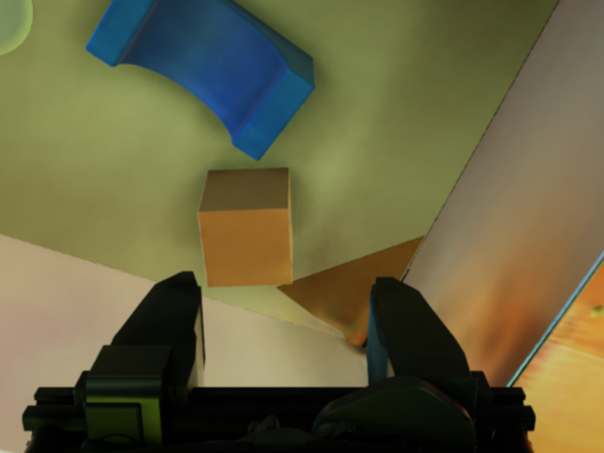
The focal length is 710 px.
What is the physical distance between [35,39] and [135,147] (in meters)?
0.047

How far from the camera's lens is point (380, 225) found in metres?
0.263

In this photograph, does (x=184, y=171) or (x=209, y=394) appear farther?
(x=184, y=171)

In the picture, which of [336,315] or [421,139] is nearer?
[421,139]

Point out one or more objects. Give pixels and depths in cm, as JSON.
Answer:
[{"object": "blue curved block", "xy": [275, 79], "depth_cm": 20.7}, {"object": "light brown block", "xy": [248, 230], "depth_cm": 22.7}]

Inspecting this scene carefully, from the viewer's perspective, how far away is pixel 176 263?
27.1 cm

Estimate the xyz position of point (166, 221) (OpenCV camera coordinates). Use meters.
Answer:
(-0.050, -0.002, 0.261)

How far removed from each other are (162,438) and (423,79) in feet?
0.487

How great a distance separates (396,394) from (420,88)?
5.32 inches

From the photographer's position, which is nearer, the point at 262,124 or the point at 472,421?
the point at 472,421

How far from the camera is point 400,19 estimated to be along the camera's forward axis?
224 mm

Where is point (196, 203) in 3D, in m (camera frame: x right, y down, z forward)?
(-0.038, -0.008, 0.257)

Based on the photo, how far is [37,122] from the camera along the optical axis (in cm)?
24.1

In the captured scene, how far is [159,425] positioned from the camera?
0.135 meters

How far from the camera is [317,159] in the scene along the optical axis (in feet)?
0.816

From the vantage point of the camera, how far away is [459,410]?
127mm

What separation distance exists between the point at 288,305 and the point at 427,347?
0.137 meters

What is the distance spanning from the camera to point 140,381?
0.134m
